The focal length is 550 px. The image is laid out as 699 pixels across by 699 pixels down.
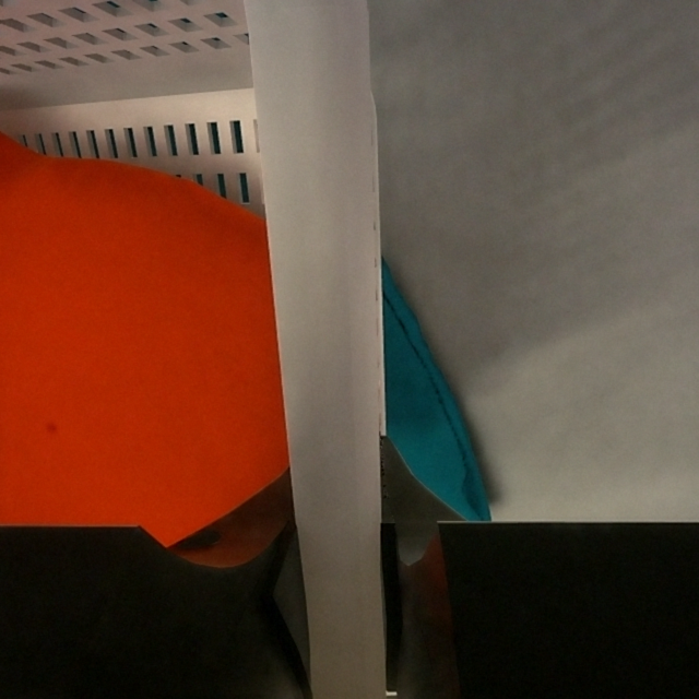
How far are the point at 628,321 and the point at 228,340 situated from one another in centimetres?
16.7

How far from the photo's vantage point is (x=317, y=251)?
64mm

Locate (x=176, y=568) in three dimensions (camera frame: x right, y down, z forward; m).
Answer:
(-0.013, 0.017, 0.041)

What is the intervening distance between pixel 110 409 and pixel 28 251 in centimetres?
5.6

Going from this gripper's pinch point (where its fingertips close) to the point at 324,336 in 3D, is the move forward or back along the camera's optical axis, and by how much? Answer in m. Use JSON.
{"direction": "back", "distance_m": 0.073}

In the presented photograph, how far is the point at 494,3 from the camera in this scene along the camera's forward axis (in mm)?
190

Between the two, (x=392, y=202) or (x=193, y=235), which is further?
(x=392, y=202)

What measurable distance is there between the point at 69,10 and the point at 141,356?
0.09m

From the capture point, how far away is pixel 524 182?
214mm

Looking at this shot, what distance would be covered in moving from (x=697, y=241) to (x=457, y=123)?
0.10 metres

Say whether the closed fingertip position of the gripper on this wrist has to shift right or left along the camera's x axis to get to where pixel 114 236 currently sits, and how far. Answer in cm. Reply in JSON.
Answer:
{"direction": "left", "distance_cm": 7.1}

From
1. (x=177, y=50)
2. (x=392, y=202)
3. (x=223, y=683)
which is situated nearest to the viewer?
(x=223, y=683)

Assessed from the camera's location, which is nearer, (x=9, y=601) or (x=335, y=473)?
(x=9, y=601)

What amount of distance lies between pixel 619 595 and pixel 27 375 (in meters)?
0.20

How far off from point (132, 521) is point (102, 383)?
0.166ft

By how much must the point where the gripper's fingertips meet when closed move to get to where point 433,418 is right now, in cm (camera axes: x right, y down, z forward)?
(4.0, 1.4, 12.4)

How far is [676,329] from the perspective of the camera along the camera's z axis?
0.734ft

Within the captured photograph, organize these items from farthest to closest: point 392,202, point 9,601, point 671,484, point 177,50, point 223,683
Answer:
point 671,484 > point 392,202 > point 177,50 > point 223,683 > point 9,601

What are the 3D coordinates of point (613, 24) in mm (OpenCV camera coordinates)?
(88, -109, 183)

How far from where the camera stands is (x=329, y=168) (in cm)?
6.0

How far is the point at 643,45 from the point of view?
18.3 centimetres

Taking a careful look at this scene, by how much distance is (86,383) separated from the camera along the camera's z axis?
0.579ft

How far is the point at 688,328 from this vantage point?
8.75 inches

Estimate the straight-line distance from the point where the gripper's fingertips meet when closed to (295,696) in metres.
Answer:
0.06

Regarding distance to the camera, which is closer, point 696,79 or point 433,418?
point 696,79

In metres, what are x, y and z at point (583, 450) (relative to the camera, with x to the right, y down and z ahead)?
(0.113, 0.049, 0.263)

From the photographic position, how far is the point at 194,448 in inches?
6.59
